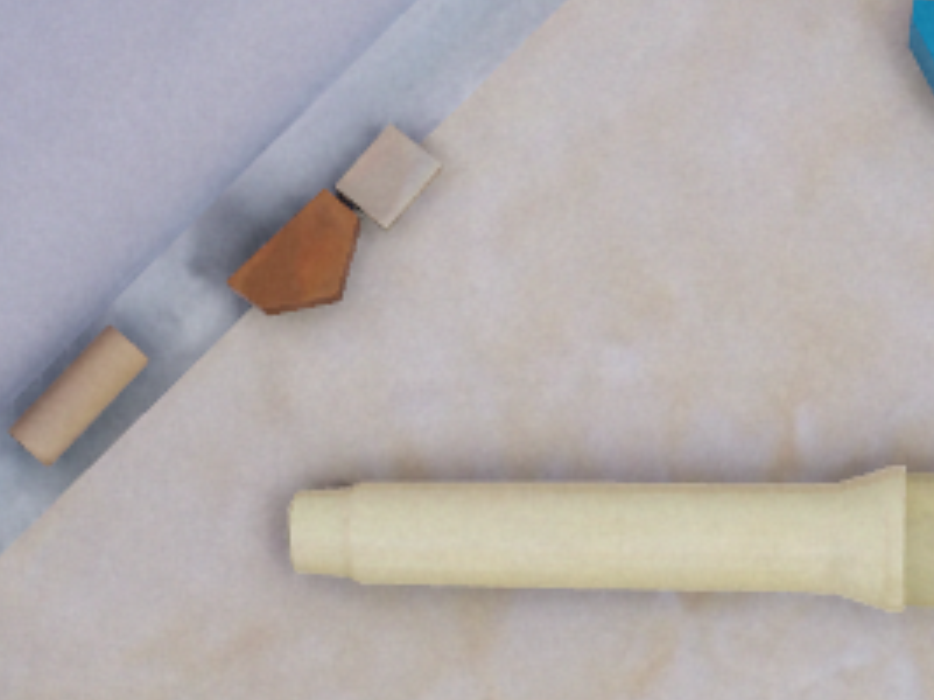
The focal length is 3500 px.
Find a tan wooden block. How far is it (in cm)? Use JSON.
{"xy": [386, 166], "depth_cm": 121.5}
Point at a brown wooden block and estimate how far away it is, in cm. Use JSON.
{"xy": [288, 260], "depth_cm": 120.2}
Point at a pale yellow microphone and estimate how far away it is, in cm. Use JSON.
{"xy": [725, 533], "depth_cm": 116.3}
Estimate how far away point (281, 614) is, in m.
1.19
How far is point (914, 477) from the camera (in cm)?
117.2
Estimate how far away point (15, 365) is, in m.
1.19
